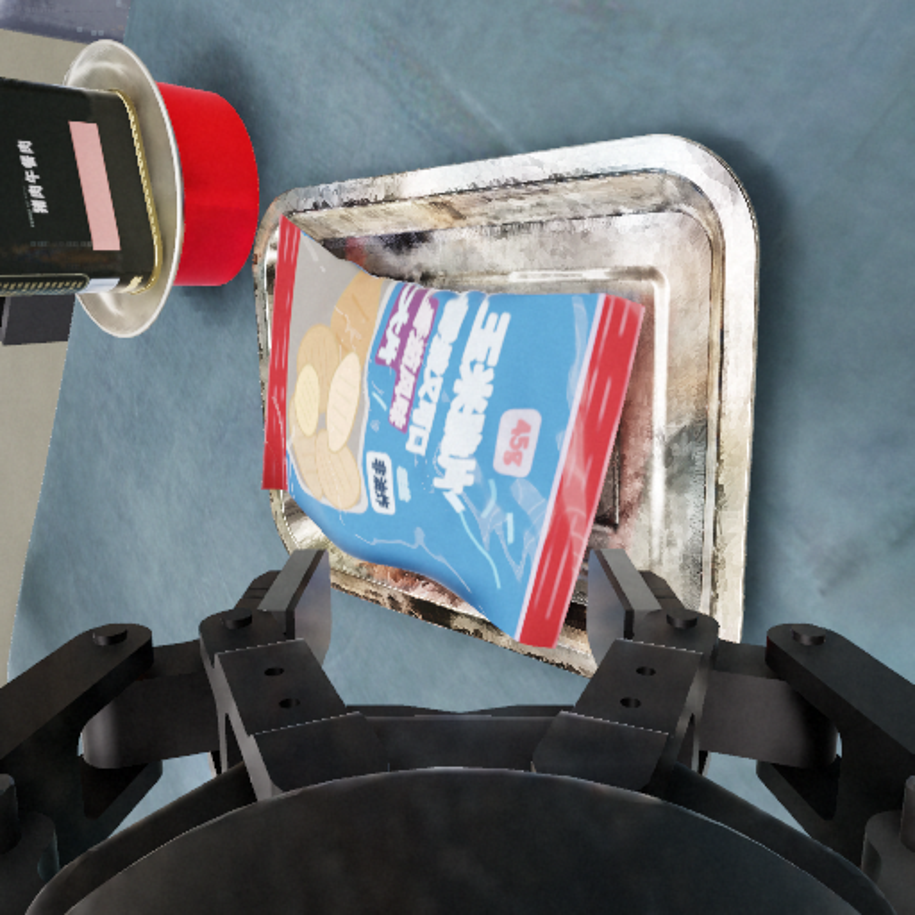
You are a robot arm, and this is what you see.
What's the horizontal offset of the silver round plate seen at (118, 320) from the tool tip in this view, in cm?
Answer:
18.1 cm left.
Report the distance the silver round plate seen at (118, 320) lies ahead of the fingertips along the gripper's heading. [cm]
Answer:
About 28.3 cm.
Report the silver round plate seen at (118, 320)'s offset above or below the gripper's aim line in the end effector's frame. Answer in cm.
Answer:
4.4 cm up.
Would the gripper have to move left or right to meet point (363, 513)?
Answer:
Left.
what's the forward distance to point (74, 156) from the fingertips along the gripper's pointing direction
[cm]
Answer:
About 23.5 cm.
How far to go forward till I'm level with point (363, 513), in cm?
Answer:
About 16.2 cm.
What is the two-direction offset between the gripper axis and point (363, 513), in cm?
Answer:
3.9 cm left; 2.8 cm down.
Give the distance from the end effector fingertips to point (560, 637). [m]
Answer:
About 0.150 m.
